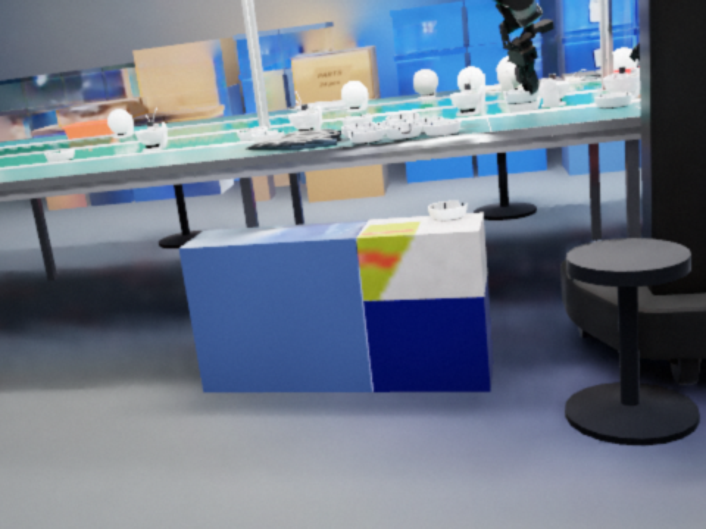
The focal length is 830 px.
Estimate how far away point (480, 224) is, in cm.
246.1
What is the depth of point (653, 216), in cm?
232.6
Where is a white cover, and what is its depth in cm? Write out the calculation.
Pixel: (449, 209)
Edge pixels: (429, 211), (466, 211)
Apparent size = 466 − 429 = 37 px
True size ≈ 11.1 cm
Distance from the camera = focal length × true size ÷ apparent size = 830 × 11.1 ÷ 37 = 249.0 cm
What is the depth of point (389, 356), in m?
2.580
